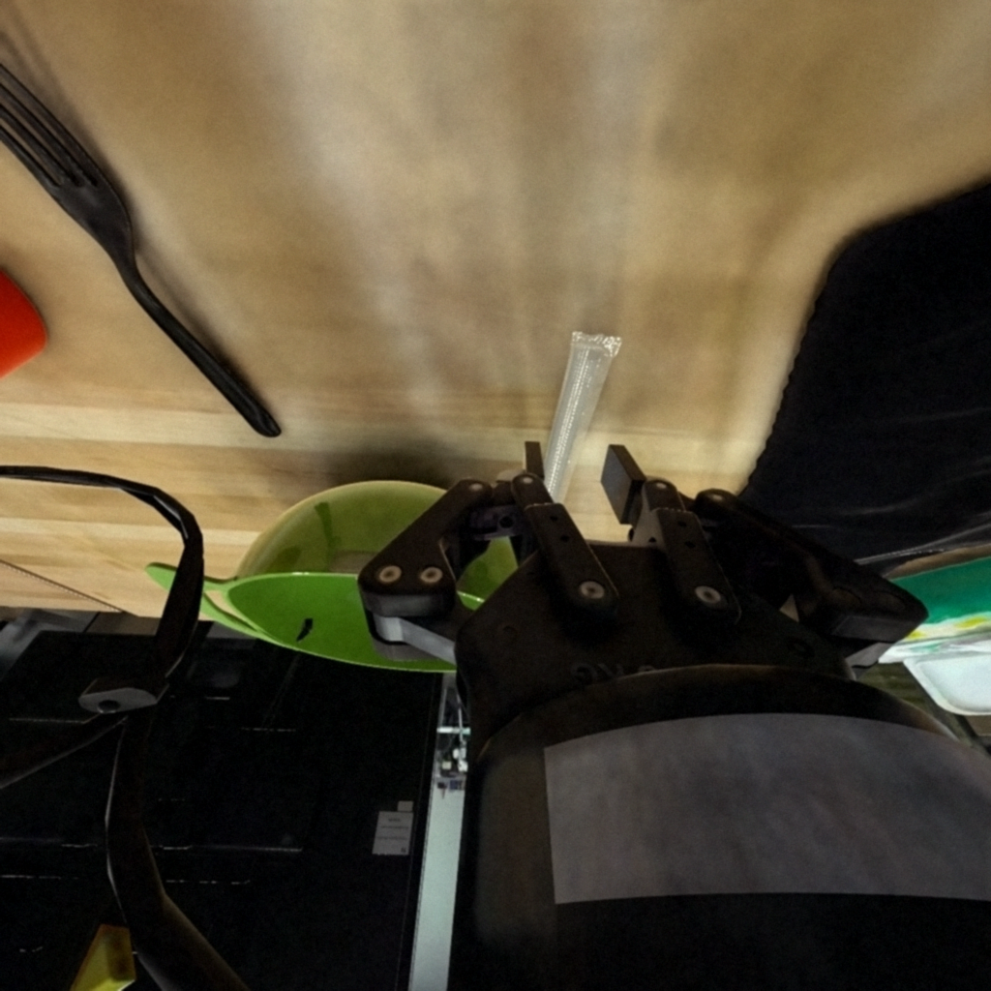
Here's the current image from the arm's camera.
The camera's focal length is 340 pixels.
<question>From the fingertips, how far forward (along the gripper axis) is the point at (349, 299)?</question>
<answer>Approximately 0.005m.</answer>
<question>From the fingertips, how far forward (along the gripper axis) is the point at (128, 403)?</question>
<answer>Approximately 0.027m.</answer>
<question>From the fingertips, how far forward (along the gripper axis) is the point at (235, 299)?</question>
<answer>Approximately 0.006m.</answer>
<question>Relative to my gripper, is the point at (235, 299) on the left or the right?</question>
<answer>left</answer>
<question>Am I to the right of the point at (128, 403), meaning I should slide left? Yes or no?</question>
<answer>Yes</answer>
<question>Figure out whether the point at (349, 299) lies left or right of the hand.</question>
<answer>The answer is left.</answer>
